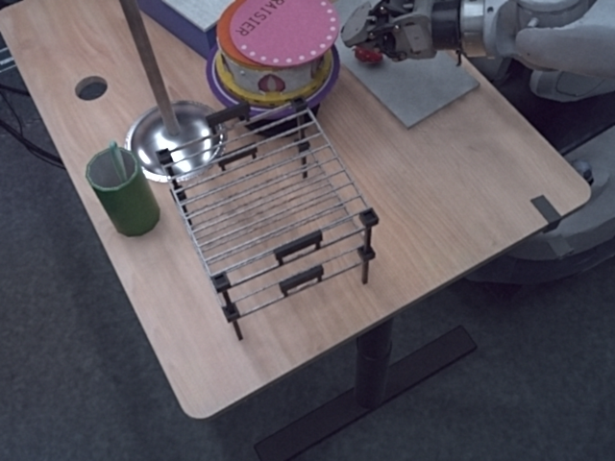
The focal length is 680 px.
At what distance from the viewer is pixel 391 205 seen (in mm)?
900

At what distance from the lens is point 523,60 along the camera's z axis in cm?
79.7

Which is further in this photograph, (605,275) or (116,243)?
(605,275)

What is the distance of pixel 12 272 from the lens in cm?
156.4

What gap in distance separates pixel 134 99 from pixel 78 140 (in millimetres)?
104

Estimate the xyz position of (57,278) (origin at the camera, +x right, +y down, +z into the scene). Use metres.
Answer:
(-0.575, 0.109, 1.552)

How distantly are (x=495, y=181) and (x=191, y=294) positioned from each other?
0.429 metres

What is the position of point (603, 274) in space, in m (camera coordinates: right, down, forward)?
(0.659, 0.097, 1.504)

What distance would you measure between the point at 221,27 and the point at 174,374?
439mm

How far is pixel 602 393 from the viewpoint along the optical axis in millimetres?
1369

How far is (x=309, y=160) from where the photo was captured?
0.943 meters

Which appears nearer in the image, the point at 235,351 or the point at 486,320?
the point at 235,351

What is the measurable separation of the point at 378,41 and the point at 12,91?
4.449 ft

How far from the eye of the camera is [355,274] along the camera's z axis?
2.792ft

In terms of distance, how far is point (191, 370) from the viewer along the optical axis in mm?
797

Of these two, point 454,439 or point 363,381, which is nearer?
point 363,381

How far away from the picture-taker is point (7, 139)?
176.6 cm
